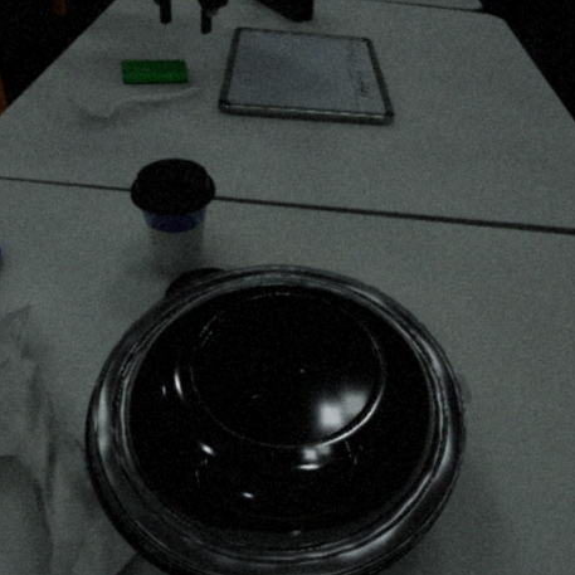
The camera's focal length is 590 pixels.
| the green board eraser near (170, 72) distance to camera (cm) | 96.0 |
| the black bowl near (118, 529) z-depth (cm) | 36.5 |
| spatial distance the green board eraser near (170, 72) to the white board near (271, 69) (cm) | 17.7 |
